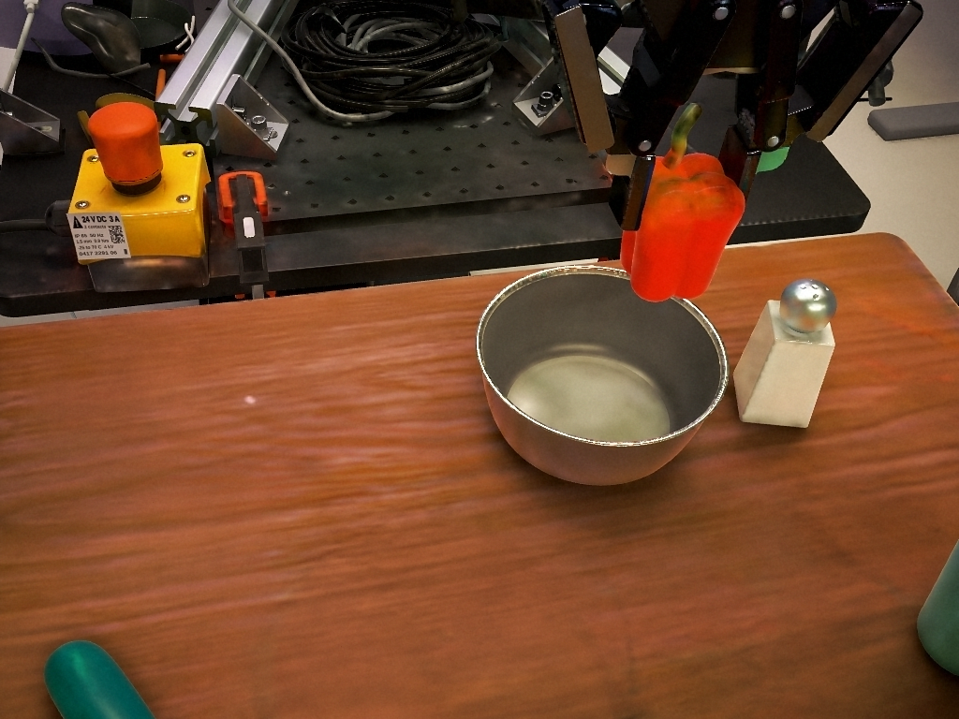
> How far is the yellow emergency stop box near [153, 232] from where the picture was taken? Use mm. Say it as you would aloud.
Five hundred ninety-eight millimetres
> Is the width of the white salt shaker above 20 millimetres? Write 1 for yes and 0 for no.
1
> What's the actual width across the yellow emergency stop box near [153, 232]? Use mm. Say it as you would aloud.
Eighty-five millimetres
> Estimate the distance between the camera and the coiled cable near [369, 36]. Use mm. Say it as you would aloud.
Seven hundred ninety-eight millimetres
> the orange red bell pepper or the silver metal bowl nearer to camera
The orange red bell pepper
